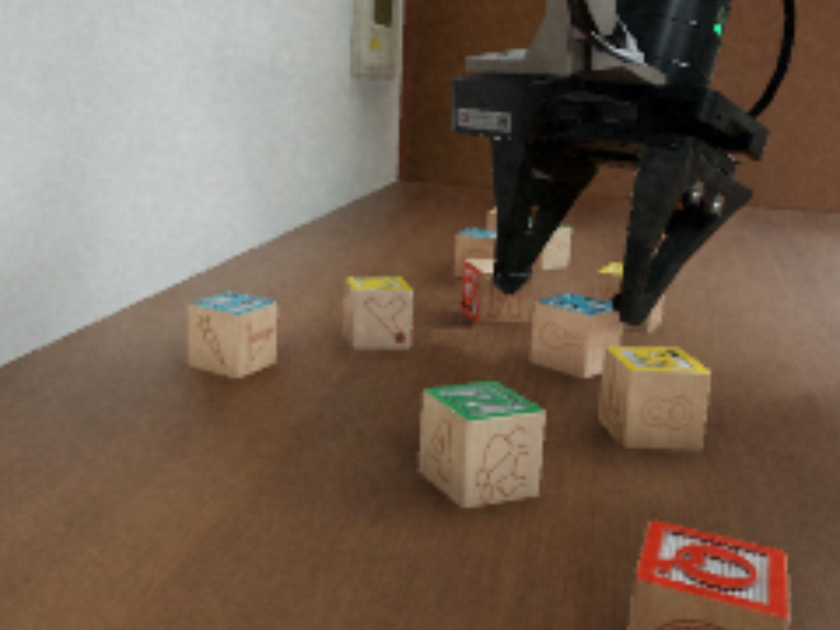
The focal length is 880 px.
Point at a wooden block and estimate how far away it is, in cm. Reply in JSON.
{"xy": [673, 390], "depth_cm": 31.8}
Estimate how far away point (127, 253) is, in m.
0.49
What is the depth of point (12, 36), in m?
0.38
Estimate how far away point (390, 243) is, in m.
0.71
